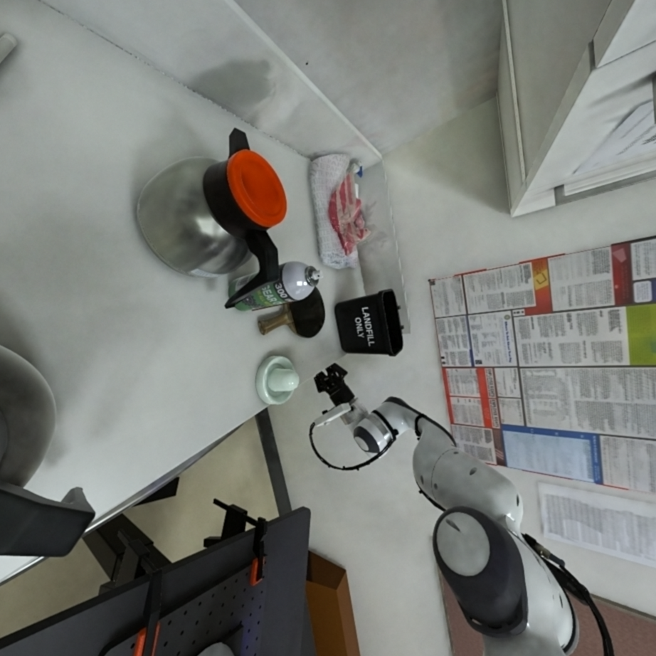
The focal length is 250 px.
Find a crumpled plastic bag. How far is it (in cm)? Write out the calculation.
Position in the image: (341, 215)
Endpoints: (337, 187), (363, 246)
Apparent size = √((363 − 337)² + (246 − 187)²) = 64 px
Real size ≈ 19.9 cm
Distance from the camera = focal length × real size ÷ apparent size = 250 × 19.9 ÷ 64 = 77.7 cm
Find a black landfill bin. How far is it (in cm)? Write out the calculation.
Position in the image: (365, 335)
Endpoints: (337, 332), (400, 320)
Apparent size = √((400 − 337)² + (332 − 320)²) = 64 px
Real size ≈ 19.9 cm
Distance from the camera = focal length × real size ÷ apparent size = 250 × 19.9 ÷ 64 = 77.7 cm
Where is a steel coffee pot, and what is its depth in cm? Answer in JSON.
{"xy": [172, 202], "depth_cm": 30.5}
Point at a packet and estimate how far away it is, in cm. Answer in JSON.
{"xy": [324, 176], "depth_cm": 74.2}
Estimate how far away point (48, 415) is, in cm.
19.9
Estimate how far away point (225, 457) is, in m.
1.364
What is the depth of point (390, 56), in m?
0.493
